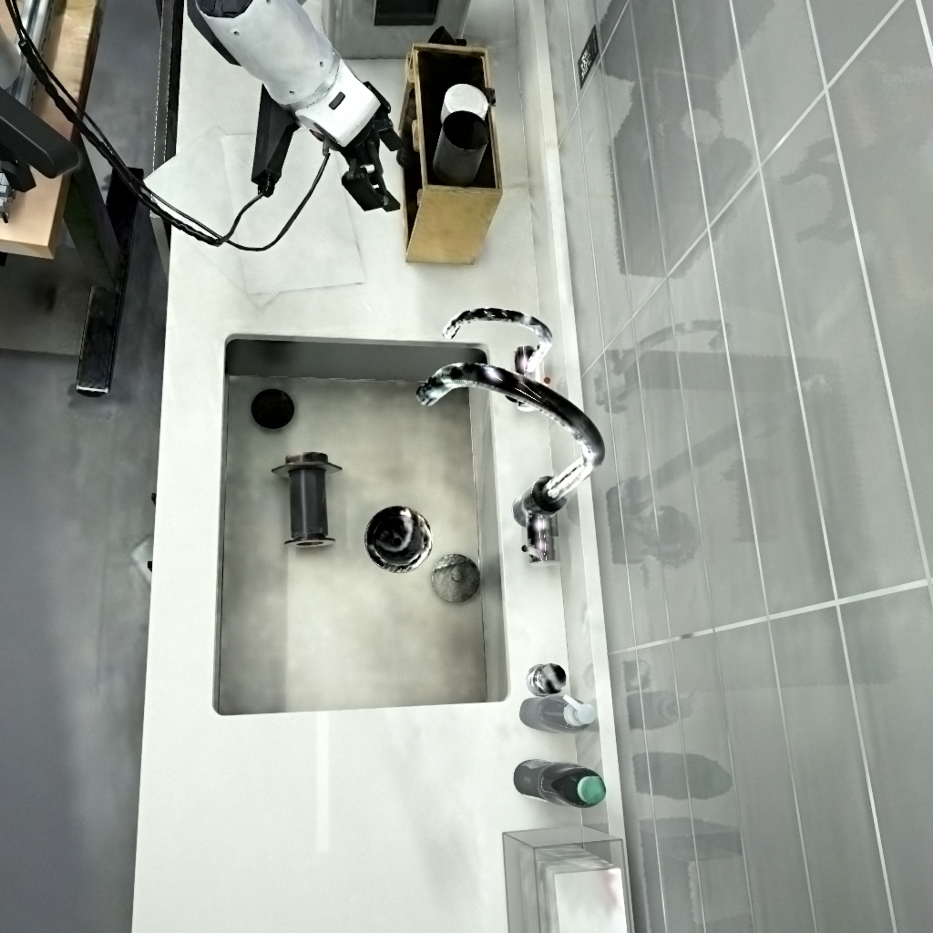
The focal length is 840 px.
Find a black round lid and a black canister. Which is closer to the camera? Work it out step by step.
Black round lid: pixel (266, 410), depth ≈ 142.2 cm
Black canister: pixel (460, 163), depth ≈ 115.2 cm
Depths: 115.2 < 142.2
Closer to the camera: black canister
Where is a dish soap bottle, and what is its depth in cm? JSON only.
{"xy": [576, 782], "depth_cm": 98.9}
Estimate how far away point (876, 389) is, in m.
0.626
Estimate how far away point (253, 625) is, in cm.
132.1
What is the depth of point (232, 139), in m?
1.370
